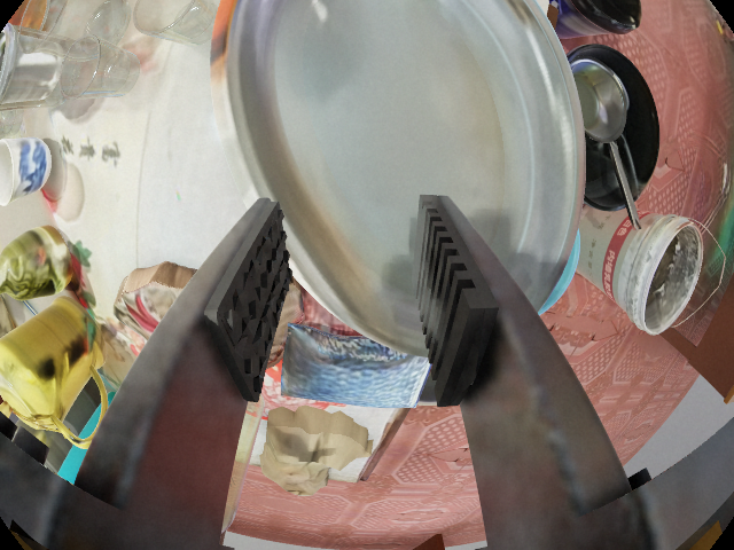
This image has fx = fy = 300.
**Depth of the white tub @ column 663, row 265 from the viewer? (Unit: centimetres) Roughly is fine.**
~58 centimeters

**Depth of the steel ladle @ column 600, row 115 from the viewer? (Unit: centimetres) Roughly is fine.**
~42 centimeters

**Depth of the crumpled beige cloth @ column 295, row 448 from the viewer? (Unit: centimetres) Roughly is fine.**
~29 centimeters

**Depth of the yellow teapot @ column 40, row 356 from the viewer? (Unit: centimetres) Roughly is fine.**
~16 centimeters

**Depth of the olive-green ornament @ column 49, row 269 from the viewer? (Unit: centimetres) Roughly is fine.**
~18 centimeters

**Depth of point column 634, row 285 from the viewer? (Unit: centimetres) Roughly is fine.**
~52 centimeters

